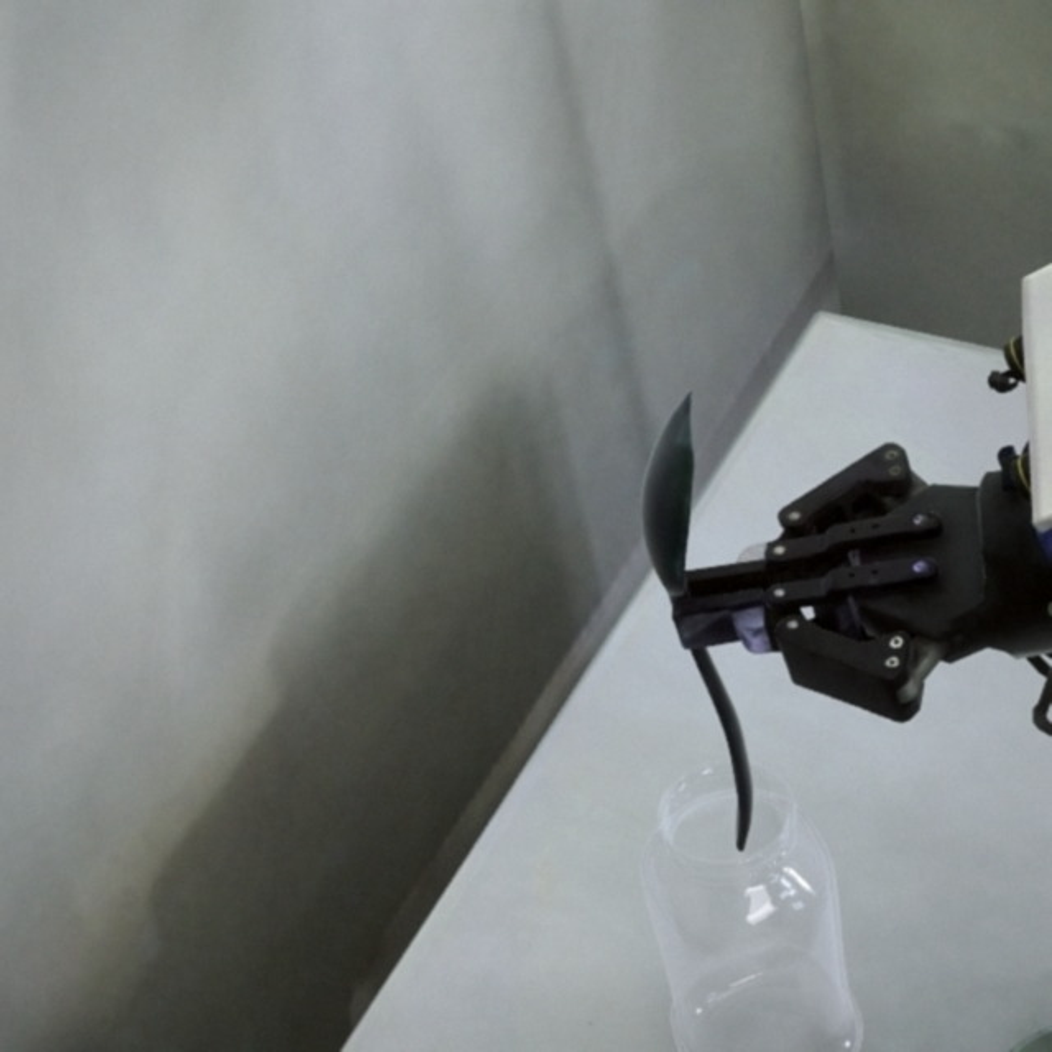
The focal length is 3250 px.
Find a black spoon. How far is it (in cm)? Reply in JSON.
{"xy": [661, 503], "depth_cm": 123.3}
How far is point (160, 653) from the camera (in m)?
1.733
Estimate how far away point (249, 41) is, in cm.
167.1
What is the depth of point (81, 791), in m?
1.697
